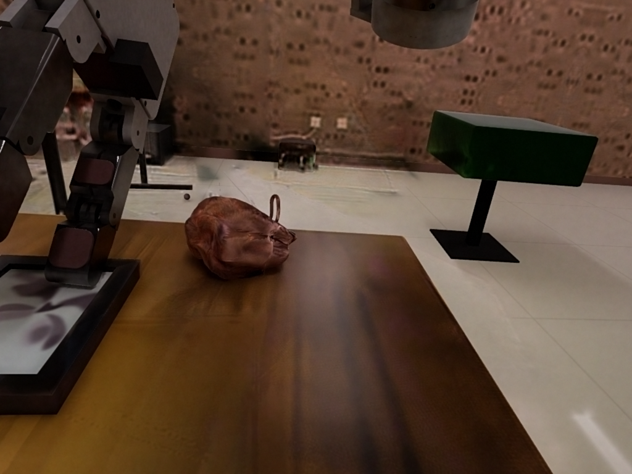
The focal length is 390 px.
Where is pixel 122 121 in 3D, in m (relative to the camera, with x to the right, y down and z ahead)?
(-0.172, -0.102, 0.349)

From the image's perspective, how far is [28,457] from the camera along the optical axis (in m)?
0.20

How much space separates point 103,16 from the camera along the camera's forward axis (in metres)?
0.28

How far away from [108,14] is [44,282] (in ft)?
0.69

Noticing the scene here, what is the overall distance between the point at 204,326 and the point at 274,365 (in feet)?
0.22

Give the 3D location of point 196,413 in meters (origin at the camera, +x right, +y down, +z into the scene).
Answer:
(-0.069, 0.103, 0.228)

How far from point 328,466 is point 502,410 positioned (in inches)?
4.82

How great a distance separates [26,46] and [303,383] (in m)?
0.26

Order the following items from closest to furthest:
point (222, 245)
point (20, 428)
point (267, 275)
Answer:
point (20, 428)
point (222, 245)
point (267, 275)

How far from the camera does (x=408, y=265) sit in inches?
16.73

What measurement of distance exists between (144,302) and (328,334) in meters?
0.15

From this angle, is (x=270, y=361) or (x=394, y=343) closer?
(x=270, y=361)

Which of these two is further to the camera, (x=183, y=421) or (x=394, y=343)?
(x=394, y=343)

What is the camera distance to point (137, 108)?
0.35 metres

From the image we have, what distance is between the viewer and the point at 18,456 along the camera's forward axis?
19.6 cm

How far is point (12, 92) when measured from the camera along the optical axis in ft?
0.71

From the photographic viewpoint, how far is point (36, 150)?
0.23 meters

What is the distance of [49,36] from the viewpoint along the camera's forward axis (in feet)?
0.76

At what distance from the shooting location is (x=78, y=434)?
21.0cm

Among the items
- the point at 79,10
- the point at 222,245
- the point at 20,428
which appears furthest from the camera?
the point at 222,245

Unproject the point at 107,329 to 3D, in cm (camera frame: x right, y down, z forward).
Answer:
(-15.1, 6.7, 28.3)

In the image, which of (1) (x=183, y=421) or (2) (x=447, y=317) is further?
(2) (x=447, y=317)

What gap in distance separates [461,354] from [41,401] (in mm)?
274
